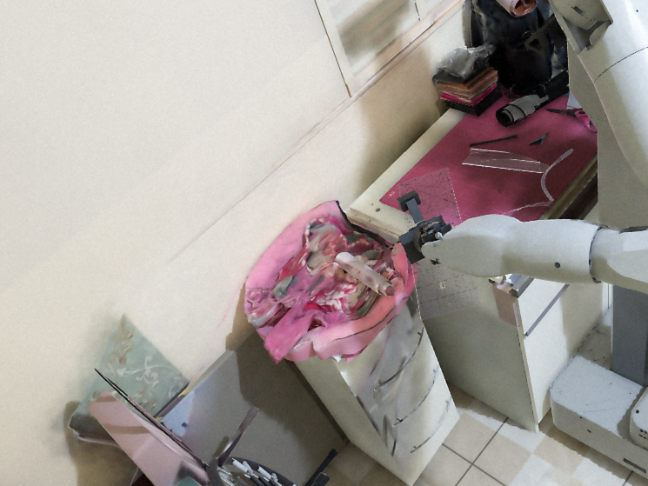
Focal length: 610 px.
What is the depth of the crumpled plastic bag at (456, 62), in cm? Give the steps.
Actual span ≈ 15.2 cm
Opposite edges: (438, 65), (487, 59)
Apparent span = sqrt((487 - 438)^2 + (65 - 59)^2) = 49 px
Distance = focal length * actual span / apparent span = 610 * 15.2 / 49 = 189.2 cm
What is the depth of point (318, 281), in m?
1.620
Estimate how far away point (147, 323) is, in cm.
149.9
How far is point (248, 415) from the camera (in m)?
1.582
